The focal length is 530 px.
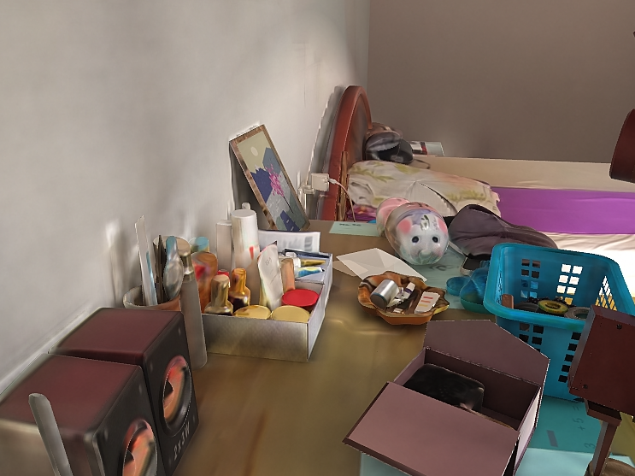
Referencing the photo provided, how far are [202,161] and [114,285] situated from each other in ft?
1.060

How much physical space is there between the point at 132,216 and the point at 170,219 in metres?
0.114

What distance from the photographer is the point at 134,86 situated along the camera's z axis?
26.02 inches

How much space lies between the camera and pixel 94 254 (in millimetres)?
597

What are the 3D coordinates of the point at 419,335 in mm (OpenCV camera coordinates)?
(156, 149, 811)

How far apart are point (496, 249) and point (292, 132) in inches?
36.30

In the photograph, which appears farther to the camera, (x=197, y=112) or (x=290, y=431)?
(x=197, y=112)

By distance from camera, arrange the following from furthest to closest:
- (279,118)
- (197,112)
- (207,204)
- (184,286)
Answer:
(279,118)
(207,204)
(197,112)
(184,286)

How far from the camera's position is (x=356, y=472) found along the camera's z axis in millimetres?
554

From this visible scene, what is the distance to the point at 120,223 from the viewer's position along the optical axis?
64.9cm

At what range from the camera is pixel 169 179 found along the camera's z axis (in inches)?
30.56

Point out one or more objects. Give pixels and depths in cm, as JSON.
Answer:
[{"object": "blue plastic basket", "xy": [511, 270], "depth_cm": 82.3}, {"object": "pink cardboard box", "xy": [396, 424], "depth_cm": 54.3}]

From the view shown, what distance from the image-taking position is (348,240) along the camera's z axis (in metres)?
1.194

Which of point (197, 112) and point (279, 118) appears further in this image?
point (279, 118)

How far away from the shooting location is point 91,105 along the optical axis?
22.61 inches

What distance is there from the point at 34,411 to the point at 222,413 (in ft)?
1.006

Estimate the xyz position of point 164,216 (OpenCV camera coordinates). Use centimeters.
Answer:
(-22.2, -3.1, 76.7)

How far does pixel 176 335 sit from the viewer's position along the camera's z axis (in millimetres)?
557
